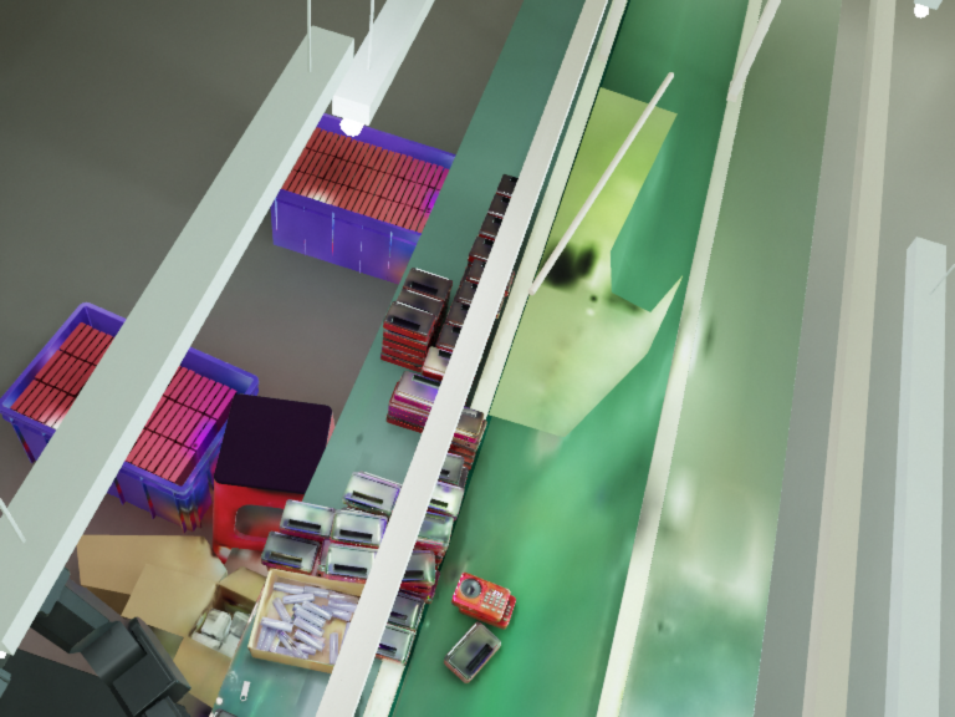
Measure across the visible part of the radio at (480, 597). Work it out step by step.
True size: about 11.3 cm
Opposite edges: (456, 587), (505, 607)
Size in the image = sqrt((505 - 456)^2 + (607 - 587)^2) = 53 px
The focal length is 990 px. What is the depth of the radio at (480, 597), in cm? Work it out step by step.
Distance from the camera = focal length * true size / size in the image = 990 * 11.3 / 53 = 211.1 cm
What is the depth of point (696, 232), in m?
2.90
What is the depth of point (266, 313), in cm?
342.8
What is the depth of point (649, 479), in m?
2.41
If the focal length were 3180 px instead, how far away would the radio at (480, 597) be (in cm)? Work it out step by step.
Distance from the camera = focal length * true size / size in the image = 3180 * 11.3 / 53 = 678.0 cm
